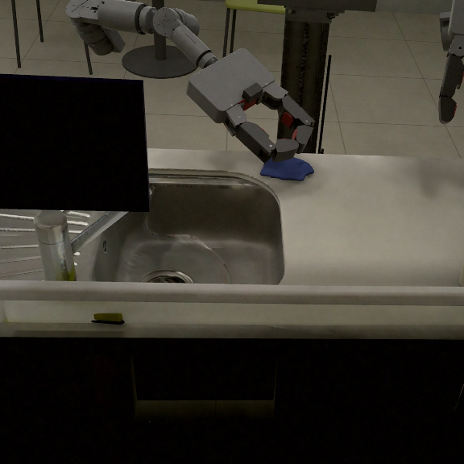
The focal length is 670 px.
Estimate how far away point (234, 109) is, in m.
1.454
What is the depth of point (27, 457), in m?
1.324
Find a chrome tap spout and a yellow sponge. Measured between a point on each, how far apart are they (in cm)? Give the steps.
Chrome tap spout: at (100, 225), depth: about 117.2 cm
Yellow sponge: at (102, 318), depth: about 113.8 cm
Difference in the image plane: about 15.9 cm
Depth difference = 117.2 - 113.8 = 3.4 cm
Total distance = sqrt(difference in the image plane^2 + depth difference^2) = sqrt(15.9^2 + 3.4^2) = 16.3 cm
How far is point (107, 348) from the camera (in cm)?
113.6
